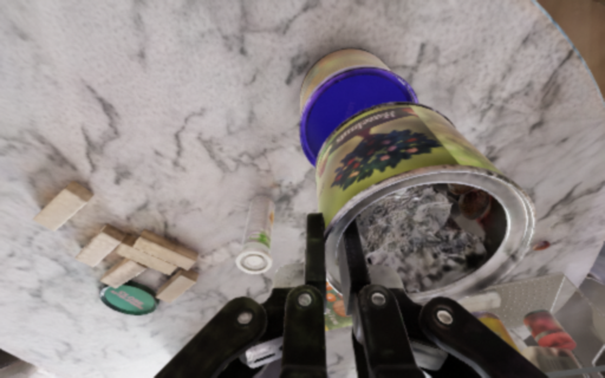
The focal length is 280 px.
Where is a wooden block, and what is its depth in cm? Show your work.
Location: (161, 243)
Opposite edges: (138, 237), (195, 262)
Size in the image = sqrt((195 - 138)^2 + (262 - 237)^2) = 62 px
Real size: about 7.6 cm
Depth = focal length * real size / size in the image = 280 * 7.6 / 62 = 34.3 cm
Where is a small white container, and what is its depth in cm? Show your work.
Location: (262, 226)
Opposite edges: (247, 222), (272, 225)
Size in the image = sqrt((272 - 247)^2 + (225 - 222)^2) = 25 px
Real size: about 2.7 cm
Depth = focal length * real size / size in the image = 280 * 2.7 / 25 = 30.2 cm
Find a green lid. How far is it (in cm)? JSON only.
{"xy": [142, 300], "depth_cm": 44.1}
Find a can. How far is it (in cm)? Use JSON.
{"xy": [334, 57], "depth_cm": 21.7}
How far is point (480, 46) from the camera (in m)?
0.23
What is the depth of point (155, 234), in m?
0.36
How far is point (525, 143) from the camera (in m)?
0.29
